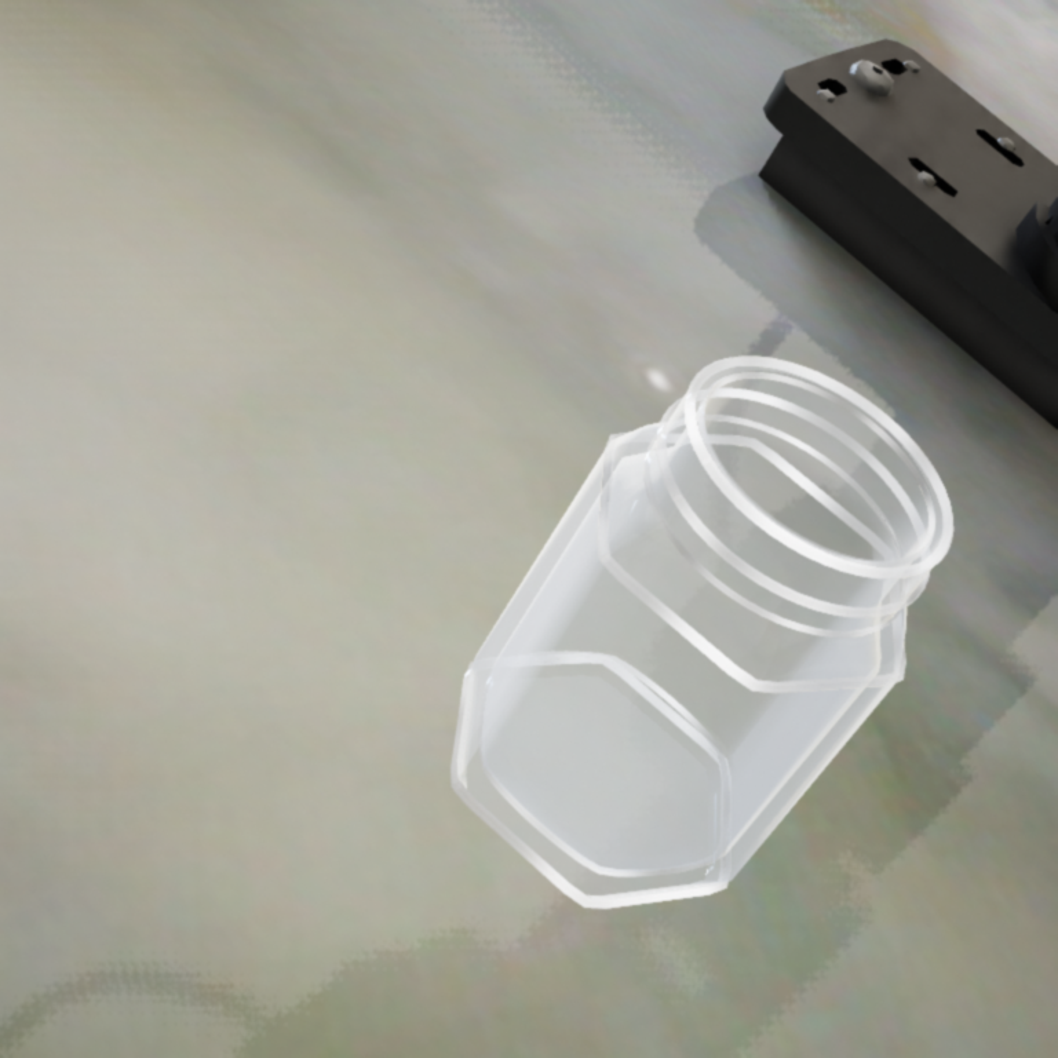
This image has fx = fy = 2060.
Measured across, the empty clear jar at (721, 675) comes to 5.4 centimetres.
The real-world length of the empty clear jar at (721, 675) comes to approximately 8.7 centimetres.
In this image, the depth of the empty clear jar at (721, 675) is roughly 28.6 centimetres.
